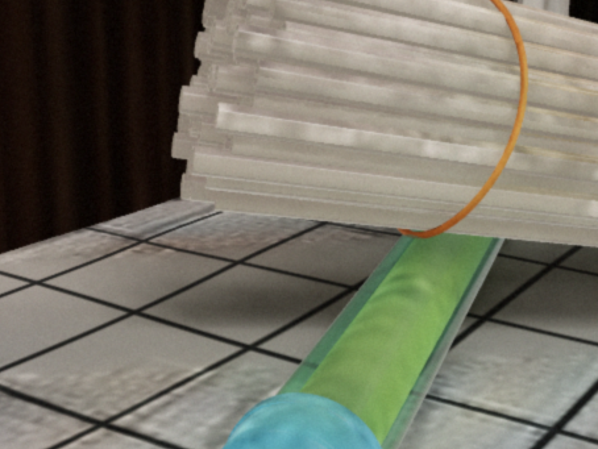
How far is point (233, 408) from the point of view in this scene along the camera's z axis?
23.6cm

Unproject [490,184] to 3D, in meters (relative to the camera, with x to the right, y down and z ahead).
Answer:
(0.040, -0.008, 0.237)

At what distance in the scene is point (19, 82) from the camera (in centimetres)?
39.3

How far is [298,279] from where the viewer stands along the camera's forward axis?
1.019 feet

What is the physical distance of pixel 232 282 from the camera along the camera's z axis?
1.013ft

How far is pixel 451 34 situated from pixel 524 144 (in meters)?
0.028

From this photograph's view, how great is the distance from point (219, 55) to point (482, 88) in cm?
5.9

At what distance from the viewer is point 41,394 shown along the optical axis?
244mm

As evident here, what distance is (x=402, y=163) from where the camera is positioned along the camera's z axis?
0.239 meters

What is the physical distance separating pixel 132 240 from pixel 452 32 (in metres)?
0.141

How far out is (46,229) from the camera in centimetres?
41.4

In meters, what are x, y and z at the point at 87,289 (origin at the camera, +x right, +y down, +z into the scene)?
(-0.055, 0.017, 0.304)

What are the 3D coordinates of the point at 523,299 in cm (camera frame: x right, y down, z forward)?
(5.8, 1.9, 29.6)

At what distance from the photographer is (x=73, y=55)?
0.412 metres

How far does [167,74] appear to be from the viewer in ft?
1.494
